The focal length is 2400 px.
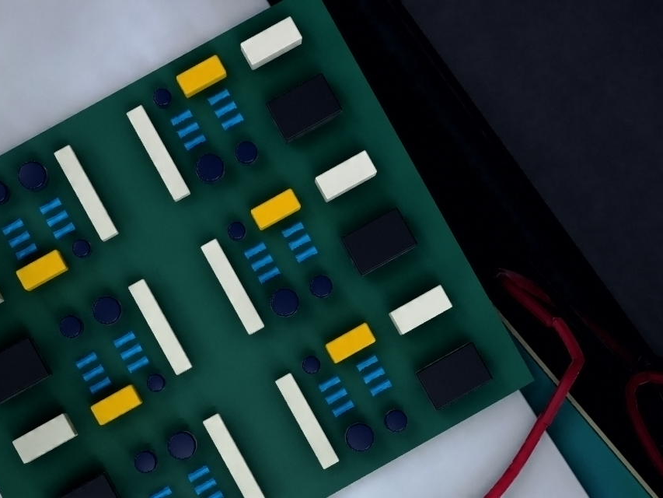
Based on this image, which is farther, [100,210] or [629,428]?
[629,428]

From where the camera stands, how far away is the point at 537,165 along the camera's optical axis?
100.4cm

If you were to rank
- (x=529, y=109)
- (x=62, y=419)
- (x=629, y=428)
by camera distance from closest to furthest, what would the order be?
1. (x=62, y=419)
2. (x=529, y=109)
3. (x=629, y=428)

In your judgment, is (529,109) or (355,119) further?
(529,109)

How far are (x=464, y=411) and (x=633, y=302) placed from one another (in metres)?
0.34

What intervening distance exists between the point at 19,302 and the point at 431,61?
0.40 m

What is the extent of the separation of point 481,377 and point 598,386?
766 millimetres

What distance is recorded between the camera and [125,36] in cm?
67.8

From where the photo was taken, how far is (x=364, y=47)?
1.43 metres

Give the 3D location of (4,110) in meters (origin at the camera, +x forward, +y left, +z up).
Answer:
(0.676, 0.092, 0.039)

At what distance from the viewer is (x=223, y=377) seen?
0.67 meters

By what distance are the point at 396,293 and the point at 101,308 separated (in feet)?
0.27

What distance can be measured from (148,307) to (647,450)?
0.15 m

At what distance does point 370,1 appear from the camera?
1143 mm

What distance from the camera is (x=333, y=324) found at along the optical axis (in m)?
0.67

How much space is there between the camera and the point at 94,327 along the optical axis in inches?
26.40

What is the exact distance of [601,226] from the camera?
100.3 centimetres

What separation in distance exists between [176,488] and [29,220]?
8.5 centimetres

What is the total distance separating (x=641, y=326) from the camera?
1.00m

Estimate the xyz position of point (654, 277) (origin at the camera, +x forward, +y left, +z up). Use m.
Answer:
(1.003, -0.135, -0.012)

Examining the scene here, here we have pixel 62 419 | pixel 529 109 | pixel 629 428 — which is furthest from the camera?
pixel 629 428

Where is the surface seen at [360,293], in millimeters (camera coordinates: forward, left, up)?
(673, -8, -13)
